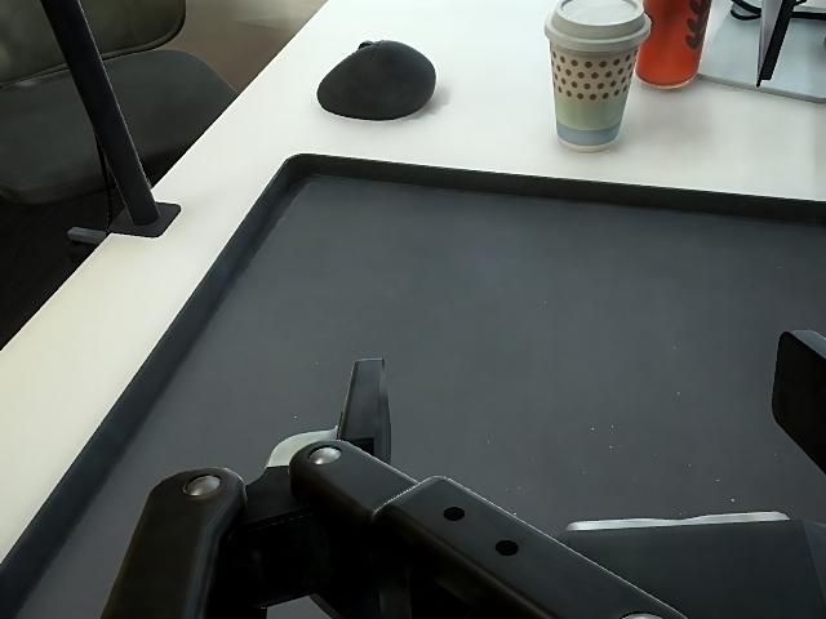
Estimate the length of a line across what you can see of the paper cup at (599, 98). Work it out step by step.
Actual span ≈ 6.6 cm
Opposite edges: (553, 97), (627, 99)
Apparent span = √((627 - 553)² + (99 - 97)²) = 74 px
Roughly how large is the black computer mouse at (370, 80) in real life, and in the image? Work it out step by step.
Actual span ≈ 12.4 cm
Opposite edges: (321, 80), (435, 80)
Apparent span = 435 - 321 = 114 px
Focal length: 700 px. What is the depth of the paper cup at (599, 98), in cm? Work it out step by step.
Distance from the camera = focal length · actual span / apparent span = 700 · 6.6 / 74 = 62.4 cm
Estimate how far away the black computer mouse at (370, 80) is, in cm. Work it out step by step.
Distance from the camera = focal length · actual span / apparent span = 700 · 12.4 / 114 = 76.1 cm
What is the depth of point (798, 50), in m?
0.783
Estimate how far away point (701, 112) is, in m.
0.715
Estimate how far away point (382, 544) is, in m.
0.094
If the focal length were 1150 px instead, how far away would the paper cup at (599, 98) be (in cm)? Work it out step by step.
Distance from the camera = focal length · actual span / apparent span = 1150 · 6.6 / 74 = 102.6 cm
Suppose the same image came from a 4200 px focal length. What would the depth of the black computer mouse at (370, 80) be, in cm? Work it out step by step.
Distance from the camera = focal length · actual span / apparent span = 4200 · 12.4 / 114 = 456.8 cm
